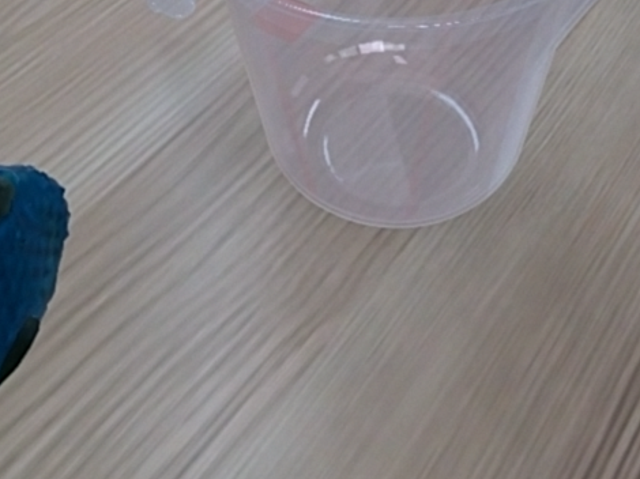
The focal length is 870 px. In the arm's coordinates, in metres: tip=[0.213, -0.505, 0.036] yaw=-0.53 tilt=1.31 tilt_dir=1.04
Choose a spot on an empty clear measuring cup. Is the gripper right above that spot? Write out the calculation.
Empty clear measuring cup: pixel (394, 6)
Spot straight below the gripper: (387, 464)
Gap right in the image: about 0.003 m
Gap up in the image: about 0.136 m
Image right, in the arm's axes = (cos(yaw), sin(yaw)) = (cos(-0.53), sin(-0.53)) = (0.863, -0.506)
Image up, in the arm's axes = (-sin(yaw), cos(yaw)) = (0.506, 0.863)
Move = gap right * image right + gap up * image up = 0.003 * (0.863, -0.506) + 0.136 * (0.506, 0.863) = (0.071, 0.116) m
Target = tip + move = (0.213, -0.505) + (0.071, 0.116) = (0.284, -0.389) m
Length of the move = sqrt(0.071^2 + 0.116^2) = 0.136 m
Lined up (within 0.02 m)? 0.136 >= 0.02, so no
